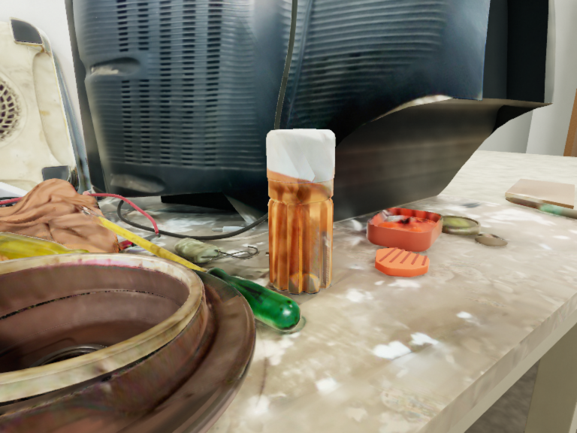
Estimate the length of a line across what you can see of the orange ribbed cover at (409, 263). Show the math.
True size ≈ 4.9 cm
Edge pixels: (375, 258), (428, 266)
Size in the image = √((428 − 375)² + (266 − 258)²) = 54 px
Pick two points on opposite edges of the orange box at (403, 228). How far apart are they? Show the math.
True size ≈ 8.7 cm
Edge pixels: (367, 224), (440, 234)
Size in the image = √((440 − 367)² + (234 − 224)²) = 74 px
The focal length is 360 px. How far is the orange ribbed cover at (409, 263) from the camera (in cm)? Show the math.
Depth = focal length × true size ÷ size in the image = 360 × 4.9 ÷ 54 = 32.7 cm
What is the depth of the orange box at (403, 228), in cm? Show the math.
Depth = focal length × true size ÷ size in the image = 360 × 8.7 ÷ 74 = 42.3 cm
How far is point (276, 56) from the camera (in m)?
0.408
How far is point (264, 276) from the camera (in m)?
0.331
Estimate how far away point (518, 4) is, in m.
0.414
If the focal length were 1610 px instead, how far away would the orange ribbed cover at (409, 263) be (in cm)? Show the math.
Depth = focal length × true size ÷ size in the image = 1610 × 4.9 ÷ 54 = 146.1 cm
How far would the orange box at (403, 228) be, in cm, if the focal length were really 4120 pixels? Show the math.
Depth = focal length × true size ÷ size in the image = 4120 × 8.7 ÷ 74 = 484.4 cm
